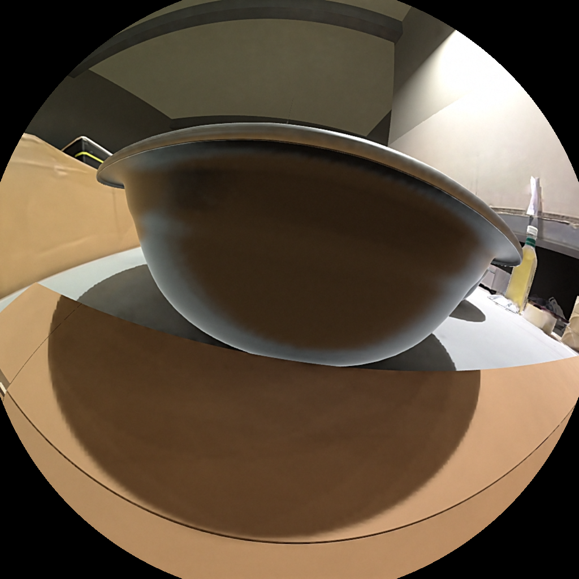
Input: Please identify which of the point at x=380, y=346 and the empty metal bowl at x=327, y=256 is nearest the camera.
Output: the empty metal bowl at x=327, y=256
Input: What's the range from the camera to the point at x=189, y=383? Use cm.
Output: I'd estimate 4.8 cm.
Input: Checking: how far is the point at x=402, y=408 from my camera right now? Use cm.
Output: About 5.1 cm from the camera.
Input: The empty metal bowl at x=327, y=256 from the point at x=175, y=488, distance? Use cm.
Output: 5.8 cm or so.
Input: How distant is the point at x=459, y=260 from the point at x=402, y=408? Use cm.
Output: Roughly 4.5 cm in a straight line.
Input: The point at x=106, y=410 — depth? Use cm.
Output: About 3.3 cm.
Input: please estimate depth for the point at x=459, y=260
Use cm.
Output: Close to 4.2 cm.
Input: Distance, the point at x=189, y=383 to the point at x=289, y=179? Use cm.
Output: Just about 5.3 cm.
